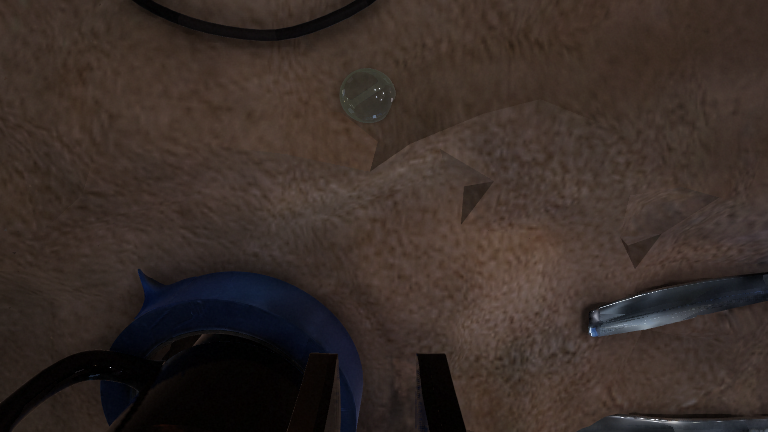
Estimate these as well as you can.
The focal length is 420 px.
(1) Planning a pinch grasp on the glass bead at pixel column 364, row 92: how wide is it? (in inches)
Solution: 0.8 inches
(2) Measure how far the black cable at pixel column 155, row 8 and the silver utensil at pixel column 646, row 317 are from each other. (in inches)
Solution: 8.6 inches
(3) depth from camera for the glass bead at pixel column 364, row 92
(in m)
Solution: 0.147 meters
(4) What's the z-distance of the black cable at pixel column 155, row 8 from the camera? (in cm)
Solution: 13.4 centimeters
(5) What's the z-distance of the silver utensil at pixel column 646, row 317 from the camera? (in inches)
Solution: 7.0 inches
